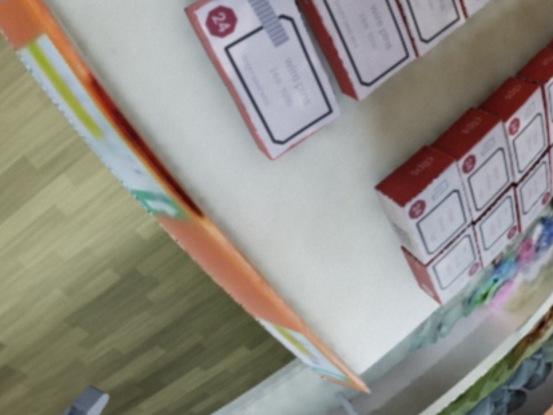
Input: I'm trying to figure out if the spot at pixel (136, 38) or the spot at pixel (314, 107) is closer to the camera. Which?
A: the spot at pixel (314, 107)
B: the spot at pixel (136, 38)
Output: B: the spot at pixel (136, 38)
Input: how about the spot at pixel (230, 132), is it farther than 7.6 cm from the camera
A: Yes
B: No
Output: A: Yes
Input: Which is at less depth: the spot at pixel (374, 92) or the spot at pixel (512, 206)?
A: the spot at pixel (374, 92)
B: the spot at pixel (512, 206)
Output: A: the spot at pixel (374, 92)
